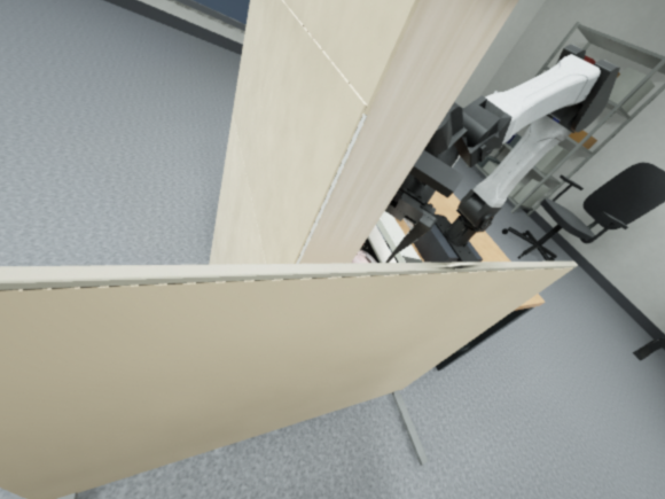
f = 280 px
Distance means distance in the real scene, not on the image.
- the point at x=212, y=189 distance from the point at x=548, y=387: 2.1 meters
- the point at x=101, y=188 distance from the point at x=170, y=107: 0.9 meters
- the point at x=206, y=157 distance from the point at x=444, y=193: 1.6 meters
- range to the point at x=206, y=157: 1.7 meters
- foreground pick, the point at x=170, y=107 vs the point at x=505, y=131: the point at x=505, y=131
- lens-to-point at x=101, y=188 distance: 1.3 meters
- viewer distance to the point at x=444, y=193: 0.3 meters
